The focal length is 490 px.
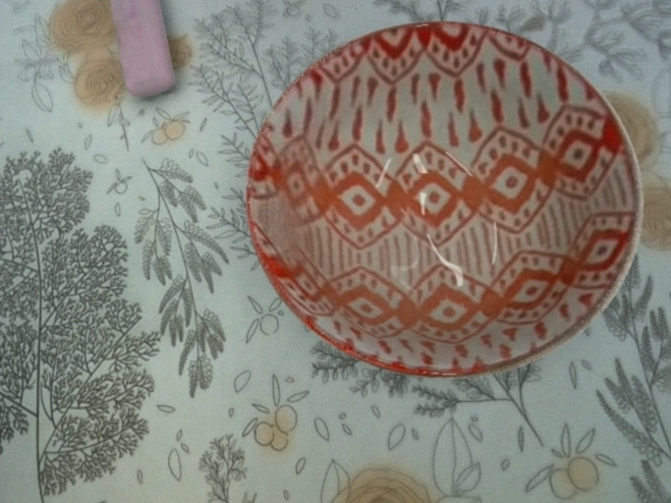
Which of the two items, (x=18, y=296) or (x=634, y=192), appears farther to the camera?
(x=18, y=296)

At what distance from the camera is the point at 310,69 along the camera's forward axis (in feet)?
0.539

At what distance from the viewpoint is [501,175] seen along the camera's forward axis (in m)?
0.189

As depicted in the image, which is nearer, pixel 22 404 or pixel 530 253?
pixel 530 253

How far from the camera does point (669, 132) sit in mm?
206

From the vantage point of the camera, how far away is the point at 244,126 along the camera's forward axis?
0.747 feet

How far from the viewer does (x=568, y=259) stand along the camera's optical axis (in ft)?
0.522

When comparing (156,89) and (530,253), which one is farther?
(156,89)

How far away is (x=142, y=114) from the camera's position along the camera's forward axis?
236 mm

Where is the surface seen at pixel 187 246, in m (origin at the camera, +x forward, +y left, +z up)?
(0.212, 0.064, 0.002)

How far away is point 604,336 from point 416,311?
73mm

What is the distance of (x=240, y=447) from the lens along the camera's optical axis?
186mm

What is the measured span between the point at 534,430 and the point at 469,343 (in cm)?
5.2

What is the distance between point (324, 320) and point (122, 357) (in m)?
0.103

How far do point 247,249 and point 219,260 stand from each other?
0.013m

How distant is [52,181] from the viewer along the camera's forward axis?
0.752 ft

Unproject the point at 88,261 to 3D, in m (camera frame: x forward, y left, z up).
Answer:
(0.215, 0.109, -0.004)
